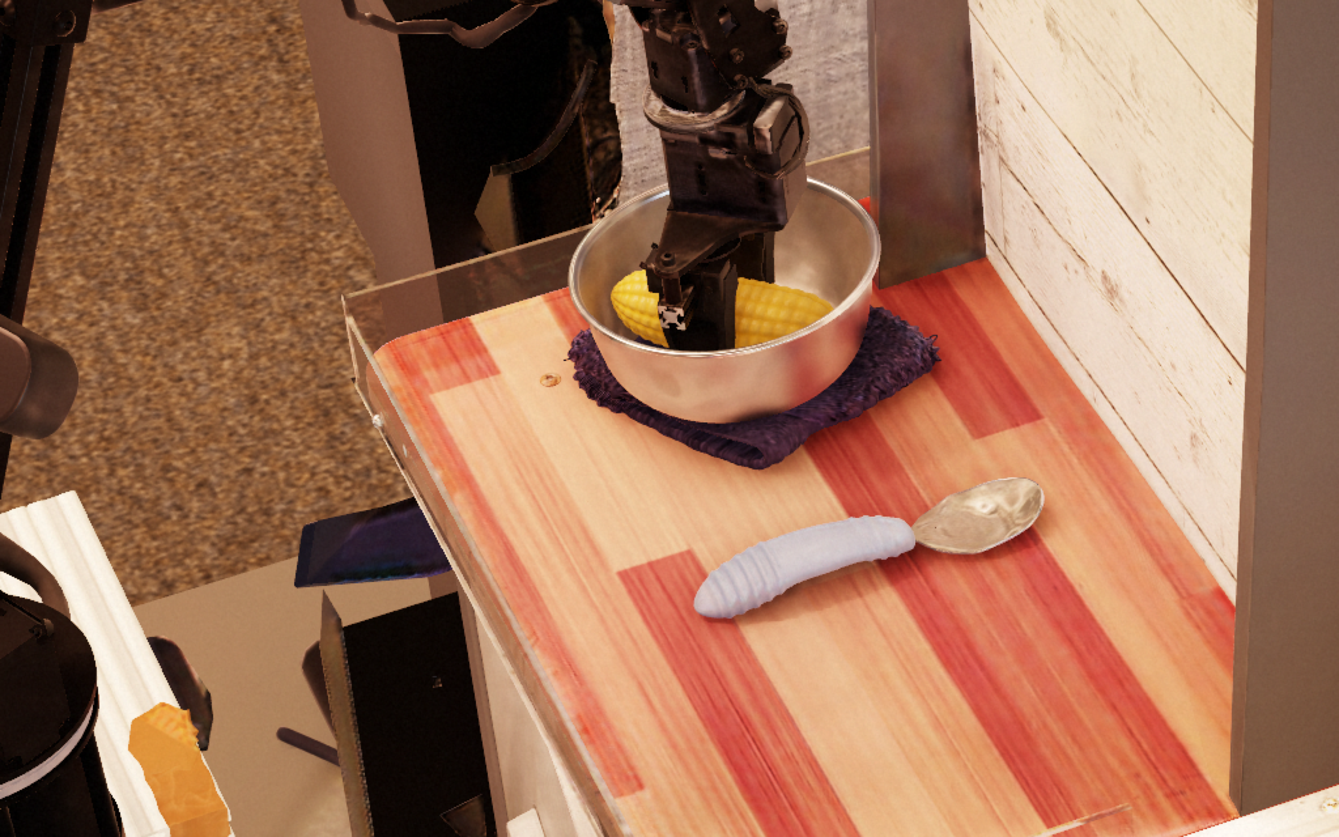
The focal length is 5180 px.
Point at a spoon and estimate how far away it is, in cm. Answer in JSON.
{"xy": [721, 591], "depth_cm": 187.2}
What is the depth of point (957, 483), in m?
1.924
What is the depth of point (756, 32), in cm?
187.1
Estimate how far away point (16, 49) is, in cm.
163.2
